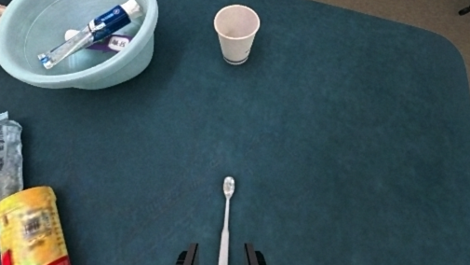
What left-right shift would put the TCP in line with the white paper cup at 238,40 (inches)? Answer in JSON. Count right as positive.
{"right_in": 1.0}
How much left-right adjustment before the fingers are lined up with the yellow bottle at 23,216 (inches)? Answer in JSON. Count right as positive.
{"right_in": -10.1}
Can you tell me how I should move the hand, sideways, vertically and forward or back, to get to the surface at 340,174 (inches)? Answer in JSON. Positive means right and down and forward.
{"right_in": 7.4, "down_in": -1.2, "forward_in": 5.8}
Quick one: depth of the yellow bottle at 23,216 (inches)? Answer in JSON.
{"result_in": 9.2}
